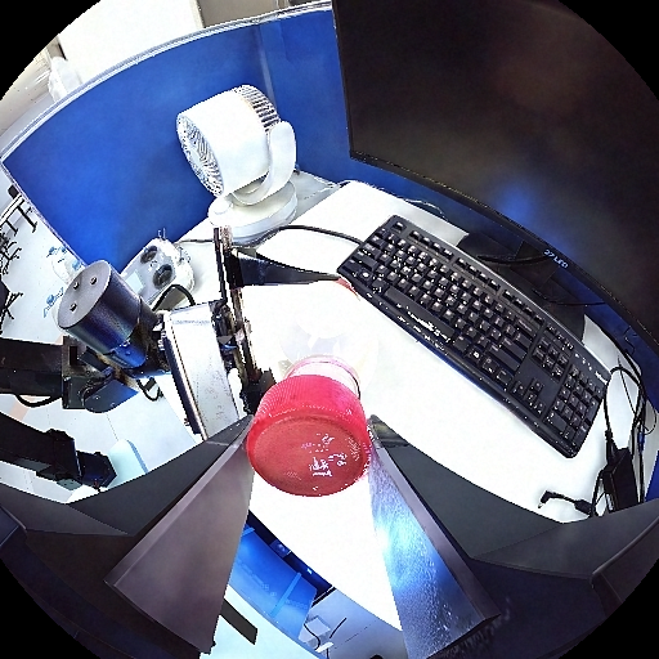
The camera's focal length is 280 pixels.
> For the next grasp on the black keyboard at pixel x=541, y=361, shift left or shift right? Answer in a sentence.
Aligning the TCP with the black keyboard at pixel x=541, y=361 requires a shift to the right.
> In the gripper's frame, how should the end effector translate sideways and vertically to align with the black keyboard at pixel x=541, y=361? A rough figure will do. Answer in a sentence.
The in-plane displacement from the gripper axis to the black keyboard at pixel x=541, y=361 amounts to 0.28 m right and 0.06 m down.
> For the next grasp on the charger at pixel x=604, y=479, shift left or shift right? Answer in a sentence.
Aligning the TCP with the charger at pixel x=604, y=479 requires a shift to the right.
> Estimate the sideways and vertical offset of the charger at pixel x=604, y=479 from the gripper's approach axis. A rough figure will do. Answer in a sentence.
To center the charger at pixel x=604, y=479 on the tool axis, the gripper moves 0.39 m right and 0.20 m down.
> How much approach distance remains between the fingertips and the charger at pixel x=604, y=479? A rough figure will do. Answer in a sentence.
The charger at pixel x=604, y=479 lies ahead of the gripper tips, along the gripper axis, by 0.08 m.
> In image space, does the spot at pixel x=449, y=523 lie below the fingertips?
Yes.
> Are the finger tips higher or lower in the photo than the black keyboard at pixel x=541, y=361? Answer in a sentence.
In the photo, the finger tips appear lower than the black keyboard at pixel x=541, y=361.
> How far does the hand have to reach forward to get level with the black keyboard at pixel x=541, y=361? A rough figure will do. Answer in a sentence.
Only counting the approach direction, the black keyboard at pixel x=541, y=361 is forward of the fingertip plane by 0.20 m.
